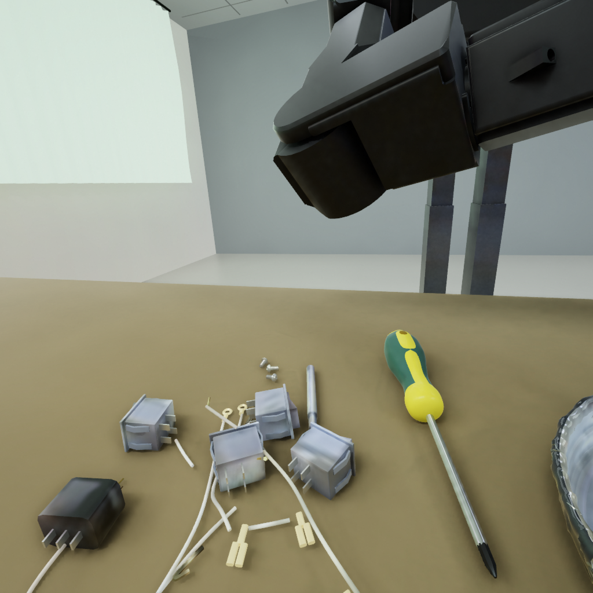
Input: What is the distance between the camera and the point at (163,443)?
Output: I'd estimate 22.5 cm.
Input: Between the point at (391,108) and the white wires at (176,575), how far is it?
Output: Best guess: 30.8 cm.
Input: Seen from the camera, which is farther off, the point at (391,108) or the grey block at (323,452)?
Output: The farther one is the point at (391,108).
